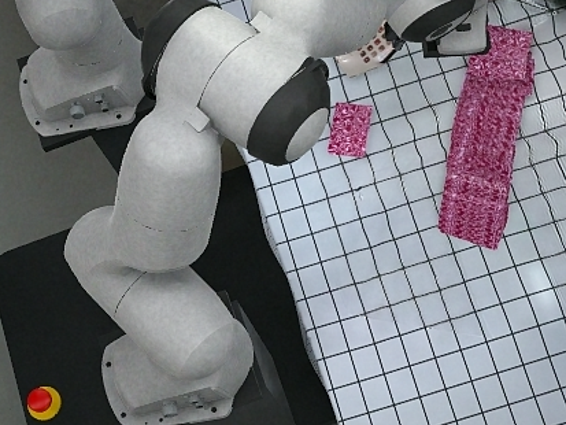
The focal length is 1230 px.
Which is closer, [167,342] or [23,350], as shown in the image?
[167,342]

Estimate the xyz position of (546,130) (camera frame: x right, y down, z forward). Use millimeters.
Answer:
(398, -123, 1855)

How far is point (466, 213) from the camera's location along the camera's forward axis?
182.4 cm

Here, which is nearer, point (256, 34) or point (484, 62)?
point (256, 34)

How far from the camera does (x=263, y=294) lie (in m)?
2.418

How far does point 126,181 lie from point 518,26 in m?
0.871

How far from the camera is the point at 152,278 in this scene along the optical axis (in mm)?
1435

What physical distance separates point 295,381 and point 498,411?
0.689 meters

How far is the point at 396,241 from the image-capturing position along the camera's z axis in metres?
1.827

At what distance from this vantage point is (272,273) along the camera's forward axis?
2.431m

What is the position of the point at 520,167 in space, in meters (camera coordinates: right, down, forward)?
(0.356, -0.067, 1.841)

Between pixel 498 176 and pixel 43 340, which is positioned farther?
pixel 43 340

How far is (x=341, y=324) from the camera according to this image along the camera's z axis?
5.889 ft

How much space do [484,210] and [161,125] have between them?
714 millimetres

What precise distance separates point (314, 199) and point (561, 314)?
0.404 m

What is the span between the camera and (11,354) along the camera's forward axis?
8.030 feet

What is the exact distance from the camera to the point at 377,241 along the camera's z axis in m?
1.831
